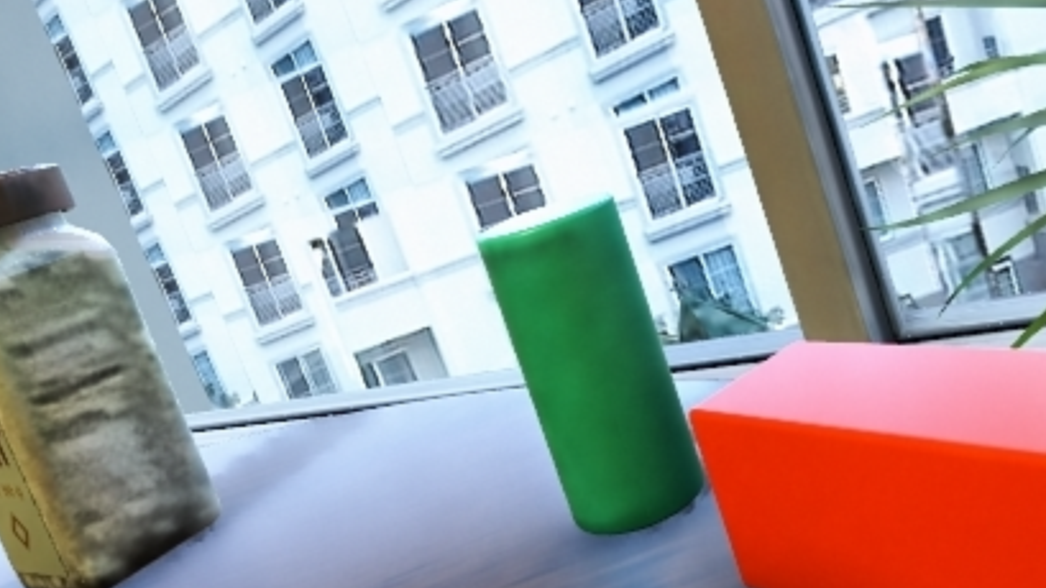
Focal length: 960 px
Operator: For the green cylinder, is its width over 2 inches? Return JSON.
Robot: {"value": false}
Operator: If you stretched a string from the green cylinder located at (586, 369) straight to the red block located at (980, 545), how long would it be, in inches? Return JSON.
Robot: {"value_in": 3.2}
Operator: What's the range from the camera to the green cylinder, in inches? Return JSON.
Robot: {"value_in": 7.0}
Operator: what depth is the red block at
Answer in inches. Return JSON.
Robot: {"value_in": 4.5}
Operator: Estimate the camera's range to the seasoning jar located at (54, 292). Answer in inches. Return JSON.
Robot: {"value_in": 9.7}
